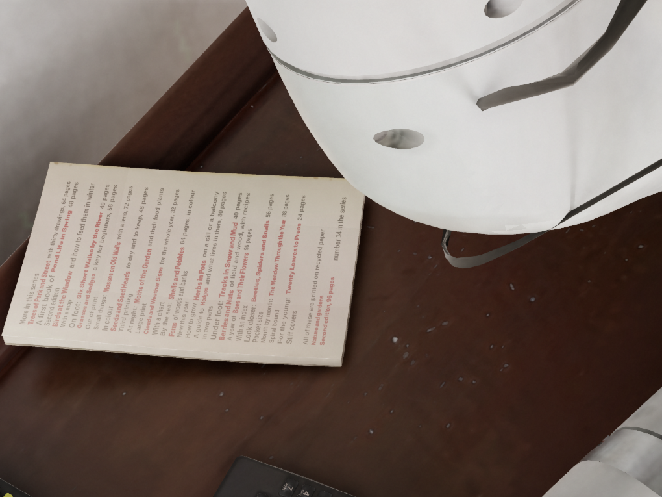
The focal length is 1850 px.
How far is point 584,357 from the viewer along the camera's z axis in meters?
0.97

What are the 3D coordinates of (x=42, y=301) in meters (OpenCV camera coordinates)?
(-0.160, 0.029, 1.028)

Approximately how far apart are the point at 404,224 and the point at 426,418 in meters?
0.14

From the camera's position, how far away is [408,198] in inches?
20.28

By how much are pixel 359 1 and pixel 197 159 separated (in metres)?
0.66

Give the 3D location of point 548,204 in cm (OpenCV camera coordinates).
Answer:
(6.0, -1.2, 51.2)

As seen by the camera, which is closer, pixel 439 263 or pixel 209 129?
pixel 439 263

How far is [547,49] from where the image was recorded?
480mm

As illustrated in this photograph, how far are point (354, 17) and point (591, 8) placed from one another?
6.3cm

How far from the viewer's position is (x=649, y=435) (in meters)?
0.65

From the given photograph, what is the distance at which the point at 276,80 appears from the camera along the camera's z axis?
1.15 metres

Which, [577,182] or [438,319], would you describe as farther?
[438,319]

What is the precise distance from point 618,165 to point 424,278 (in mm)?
515

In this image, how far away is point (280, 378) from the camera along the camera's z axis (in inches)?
39.44

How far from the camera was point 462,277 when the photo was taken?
1.02m

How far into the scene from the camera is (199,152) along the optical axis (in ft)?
3.69

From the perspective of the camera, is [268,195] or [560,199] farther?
[268,195]
